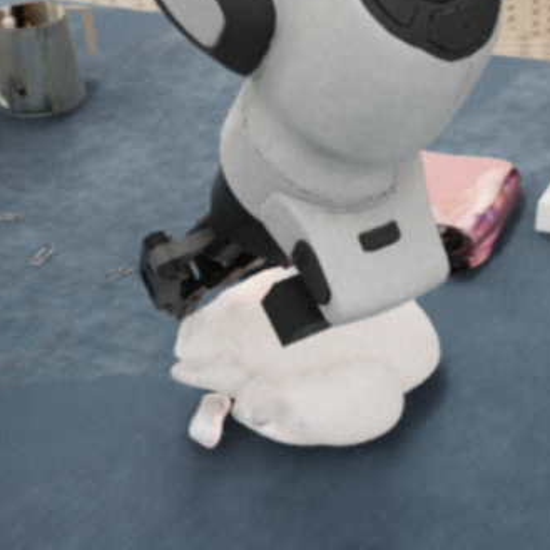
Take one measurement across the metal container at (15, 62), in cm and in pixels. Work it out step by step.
Actual span ≈ 10.1 cm
Edge pixels: (15, 3), (15, 117)
Apparent span = 117 − 3 = 114 px
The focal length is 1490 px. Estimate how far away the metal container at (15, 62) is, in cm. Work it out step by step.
Distance from the camera = focal length × actual span / apparent span = 1490 × 10.1 / 114 = 132.0 cm
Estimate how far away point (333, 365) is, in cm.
81.9
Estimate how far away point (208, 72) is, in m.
1.32
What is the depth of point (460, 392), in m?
0.87
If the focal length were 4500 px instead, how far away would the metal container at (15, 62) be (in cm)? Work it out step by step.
Distance from the camera = focal length × actual span / apparent span = 4500 × 10.1 / 114 = 398.7 cm
